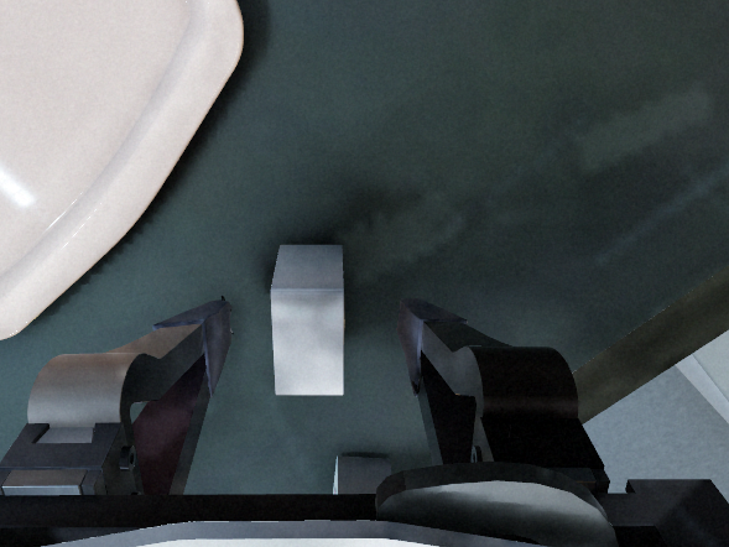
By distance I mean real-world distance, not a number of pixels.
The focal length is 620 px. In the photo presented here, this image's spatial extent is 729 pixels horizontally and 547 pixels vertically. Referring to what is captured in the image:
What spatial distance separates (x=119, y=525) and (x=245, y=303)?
120 mm

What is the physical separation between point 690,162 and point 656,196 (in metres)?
0.01

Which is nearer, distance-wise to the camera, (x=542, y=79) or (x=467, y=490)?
(x=467, y=490)

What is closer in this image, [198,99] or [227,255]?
[198,99]

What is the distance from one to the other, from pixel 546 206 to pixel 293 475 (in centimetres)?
14.4

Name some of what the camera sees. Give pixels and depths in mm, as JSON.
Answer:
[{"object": "white block", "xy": [311, 343], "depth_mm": 184}]

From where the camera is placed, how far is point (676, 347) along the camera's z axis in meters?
0.24

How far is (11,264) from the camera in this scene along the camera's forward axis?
0.21m

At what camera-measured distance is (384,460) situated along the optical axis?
0.813 feet

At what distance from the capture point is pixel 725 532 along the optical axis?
10.5 cm

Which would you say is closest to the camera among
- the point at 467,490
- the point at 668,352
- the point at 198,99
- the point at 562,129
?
the point at 467,490

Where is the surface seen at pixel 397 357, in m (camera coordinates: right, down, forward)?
(0.012, 0.031, 0.231)

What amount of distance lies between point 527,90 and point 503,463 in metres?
0.13

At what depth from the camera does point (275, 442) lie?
245 millimetres

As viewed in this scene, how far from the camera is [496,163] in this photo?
202mm

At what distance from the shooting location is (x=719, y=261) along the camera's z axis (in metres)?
0.22

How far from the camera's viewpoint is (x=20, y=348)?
22.2 cm

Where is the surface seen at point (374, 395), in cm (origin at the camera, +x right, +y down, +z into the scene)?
(0.4, 4.6, 23.8)
